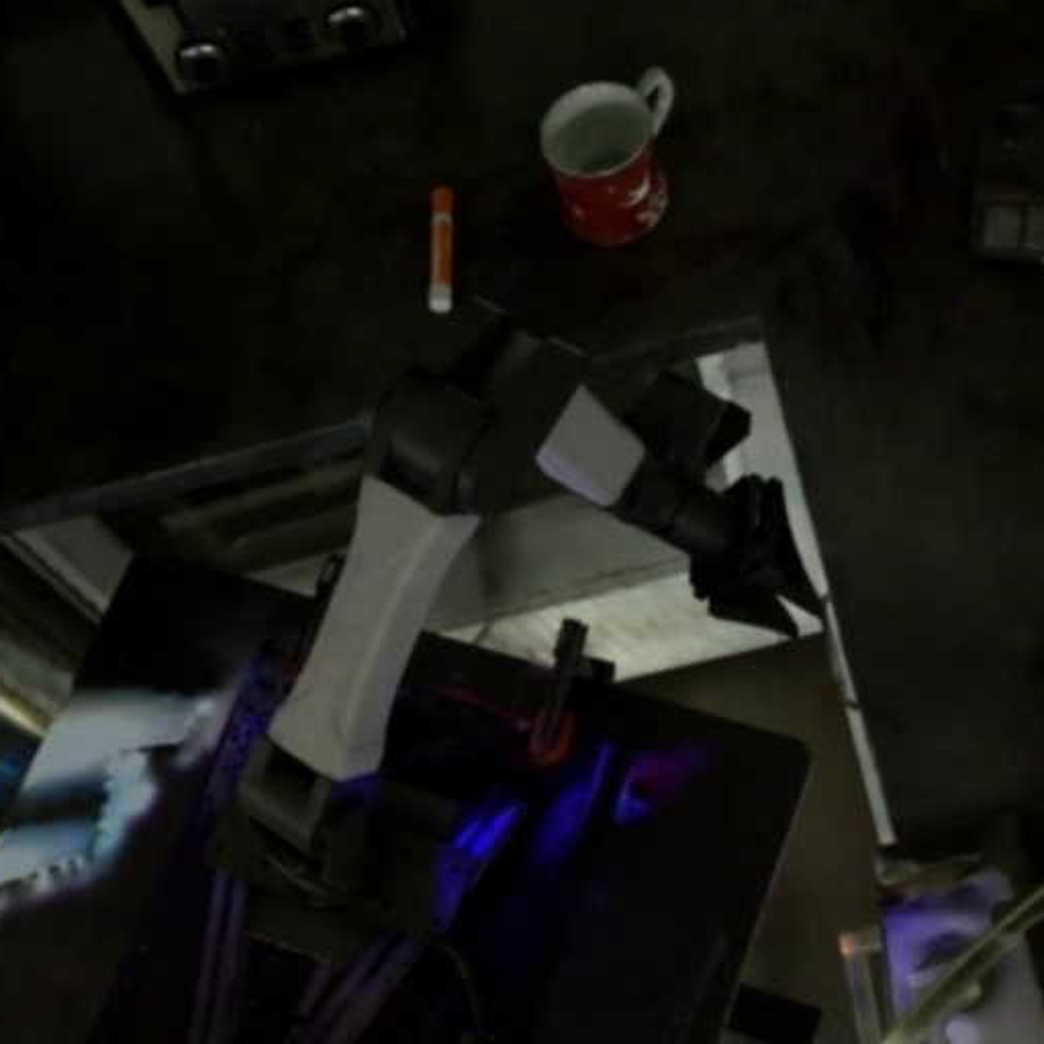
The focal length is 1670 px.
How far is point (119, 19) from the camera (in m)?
1.469
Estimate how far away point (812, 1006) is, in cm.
192.8
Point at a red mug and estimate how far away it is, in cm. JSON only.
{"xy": [591, 164], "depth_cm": 144.2}
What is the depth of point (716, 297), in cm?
138.1
